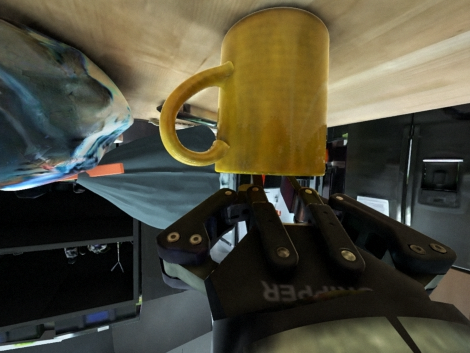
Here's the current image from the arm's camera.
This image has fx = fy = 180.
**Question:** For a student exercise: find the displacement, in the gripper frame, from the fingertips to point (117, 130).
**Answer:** left: 0.156 m, then up: 0.036 m, then forward: 0.037 m

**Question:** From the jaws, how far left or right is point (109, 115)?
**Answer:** left: 0.146 m

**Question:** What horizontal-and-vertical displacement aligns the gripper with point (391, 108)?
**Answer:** right: 0.204 m, then up: 0.049 m

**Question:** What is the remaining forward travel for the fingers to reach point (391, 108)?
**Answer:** 0.148 m

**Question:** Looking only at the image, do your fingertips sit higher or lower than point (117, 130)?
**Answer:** lower

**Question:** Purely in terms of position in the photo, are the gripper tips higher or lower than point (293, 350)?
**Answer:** higher

